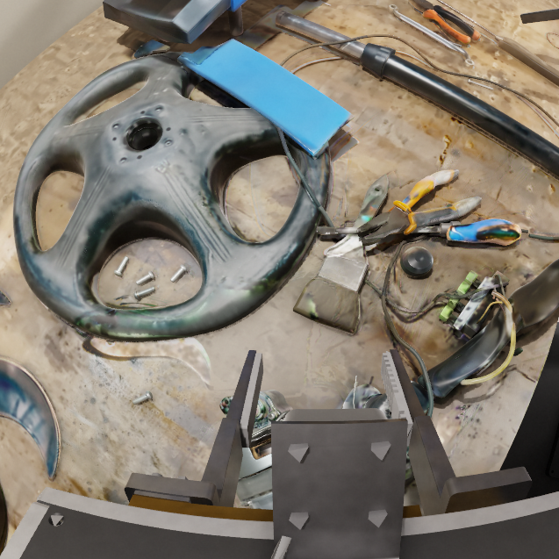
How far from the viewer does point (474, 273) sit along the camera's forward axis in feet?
1.384

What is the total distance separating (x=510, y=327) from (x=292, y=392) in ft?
0.717

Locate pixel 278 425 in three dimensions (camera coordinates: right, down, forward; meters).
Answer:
(0.000, 0.029, 0.079)

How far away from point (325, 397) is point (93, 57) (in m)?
0.628

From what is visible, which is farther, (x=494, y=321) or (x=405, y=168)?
(x=405, y=168)

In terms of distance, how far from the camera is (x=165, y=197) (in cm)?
40.0

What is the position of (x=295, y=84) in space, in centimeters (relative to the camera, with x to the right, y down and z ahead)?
(1.7, -23.8, 47.1)

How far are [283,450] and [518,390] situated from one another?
41.7 cm

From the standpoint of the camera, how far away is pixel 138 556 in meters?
0.079

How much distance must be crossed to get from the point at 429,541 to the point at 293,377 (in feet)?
1.084

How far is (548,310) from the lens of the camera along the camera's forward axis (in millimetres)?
351

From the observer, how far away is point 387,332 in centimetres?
42.2

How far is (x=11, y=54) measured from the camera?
728mm

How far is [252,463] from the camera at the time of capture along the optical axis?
309 mm

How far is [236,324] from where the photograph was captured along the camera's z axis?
42.8cm

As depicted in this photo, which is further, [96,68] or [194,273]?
[96,68]

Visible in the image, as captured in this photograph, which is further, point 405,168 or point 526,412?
point 526,412
